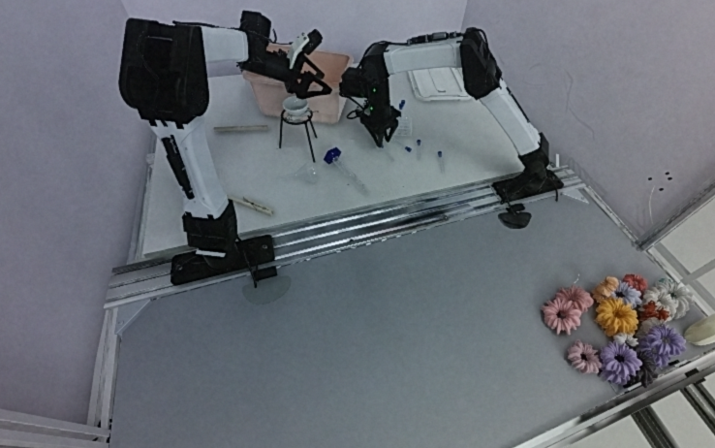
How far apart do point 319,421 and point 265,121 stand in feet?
2.75

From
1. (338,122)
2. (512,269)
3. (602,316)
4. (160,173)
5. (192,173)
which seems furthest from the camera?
(338,122)

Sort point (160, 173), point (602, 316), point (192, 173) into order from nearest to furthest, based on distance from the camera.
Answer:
point (192, 173)
point (602, 316)
point (160, 173)

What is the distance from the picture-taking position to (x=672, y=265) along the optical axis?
1454 millimetres

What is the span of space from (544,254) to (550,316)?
0.17m

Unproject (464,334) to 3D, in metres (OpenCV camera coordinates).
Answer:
(0.226, 0.223, 0.687)

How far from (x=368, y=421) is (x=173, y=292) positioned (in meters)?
0.46

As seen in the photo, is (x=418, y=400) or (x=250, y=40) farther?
(x=250, y=40)

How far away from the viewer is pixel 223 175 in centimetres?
94.8

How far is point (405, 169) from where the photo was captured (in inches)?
37.73

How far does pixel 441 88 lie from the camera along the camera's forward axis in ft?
3.91

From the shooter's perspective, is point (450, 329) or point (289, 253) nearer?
point (450, 329)

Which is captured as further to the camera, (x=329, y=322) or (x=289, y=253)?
(x=289, y=253)

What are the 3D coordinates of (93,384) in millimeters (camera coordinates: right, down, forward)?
(-442, 269, 659)

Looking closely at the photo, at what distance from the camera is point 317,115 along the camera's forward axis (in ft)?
3.44

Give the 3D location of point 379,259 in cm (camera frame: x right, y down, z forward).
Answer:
(5.8, 7.9, 79.1)

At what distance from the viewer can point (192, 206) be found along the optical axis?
63.9 centimetres

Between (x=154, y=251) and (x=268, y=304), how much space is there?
11.62 inches

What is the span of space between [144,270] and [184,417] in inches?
12.19

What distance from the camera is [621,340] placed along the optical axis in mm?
625

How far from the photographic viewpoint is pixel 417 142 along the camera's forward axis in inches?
39.95

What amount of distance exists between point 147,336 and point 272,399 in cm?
27.2

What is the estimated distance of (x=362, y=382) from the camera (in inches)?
25.39
